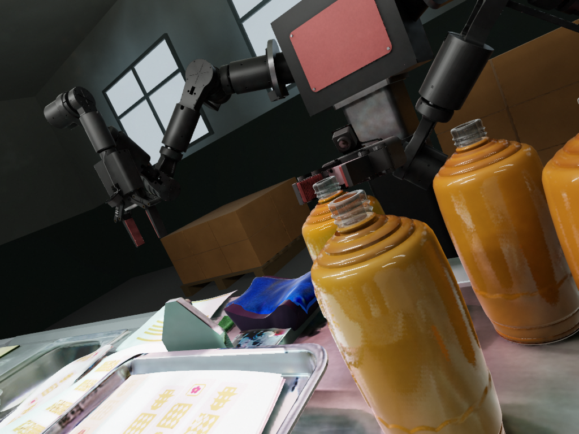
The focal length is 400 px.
The orange-brown bottle located at 414,338 is at a depth of 22.4 centimeters.
Of the point at 411,194 and the point at 439,425, the shallower in depth is the point at 439,425.
The distance from the camera to the point at 178,159 comes out to 116.2 centimeters.
Between the point at 574,378 and the point at 426,47, the greater distance from the camera belongs to the point at 426,47.
Relative to the camera, the point at 1,365 sits at a depth of 124.8 centimeters.
The point at 190,369 lies at roughly 45.8 centimeters from the camera.
